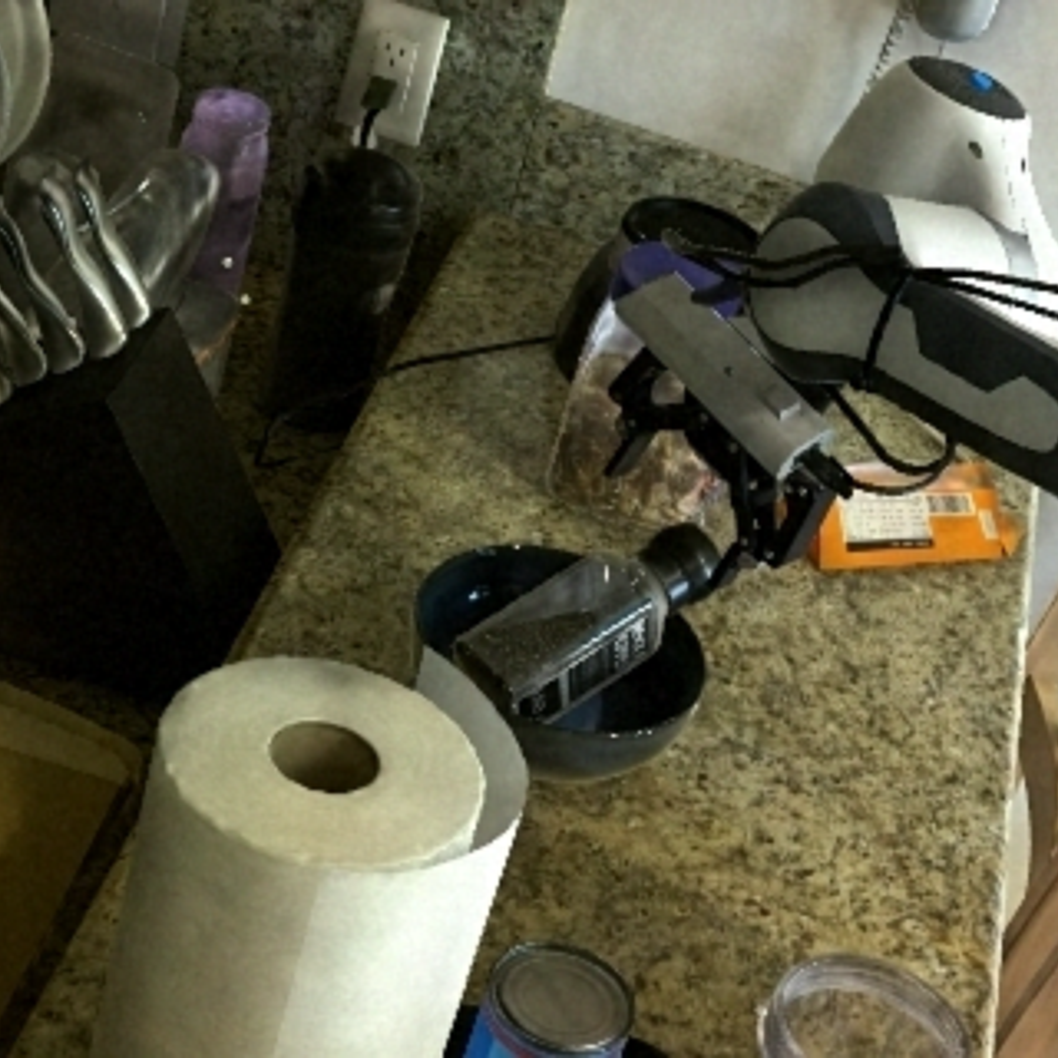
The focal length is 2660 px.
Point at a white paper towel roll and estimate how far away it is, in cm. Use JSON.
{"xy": [371, 848], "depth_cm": 108.4}
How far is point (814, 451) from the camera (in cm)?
141.2
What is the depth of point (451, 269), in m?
2.102
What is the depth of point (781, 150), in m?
2.159
